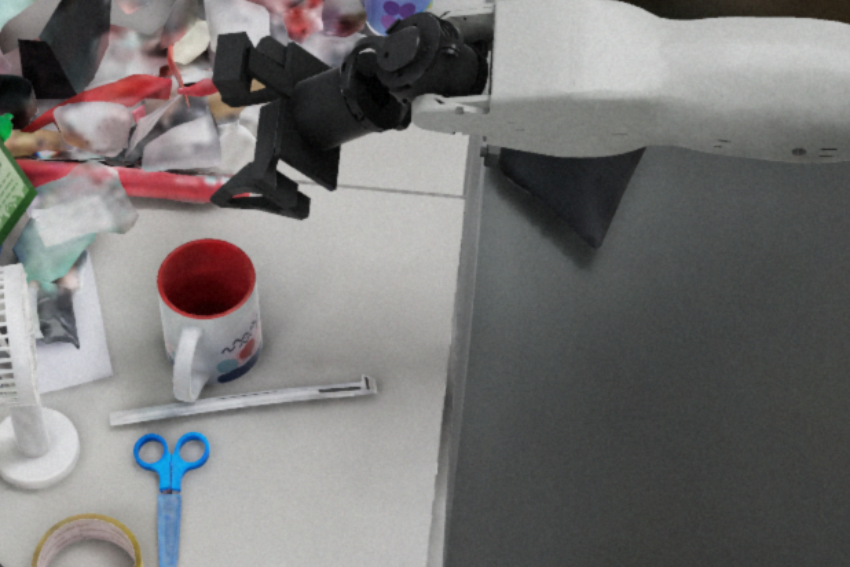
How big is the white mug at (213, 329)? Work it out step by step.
Real span ≈ 12.2 cm
Endpoints: (200, 239), (221, 383)
Span in the image = sqrt((221 - 200)^2 + (383 - 239)^2) = 146 px
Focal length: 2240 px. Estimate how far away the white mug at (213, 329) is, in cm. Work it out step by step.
Distance = focal length * real span / span in the image = 2240 * 12.2 / 146 = 187.2 cm
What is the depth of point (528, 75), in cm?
160.9
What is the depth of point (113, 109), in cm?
194.7
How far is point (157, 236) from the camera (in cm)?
194.5
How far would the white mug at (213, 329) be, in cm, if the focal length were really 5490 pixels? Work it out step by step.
Distance = focal length * real span / span in the image = 5490 * 12.2 / 146 = 458.8 cm
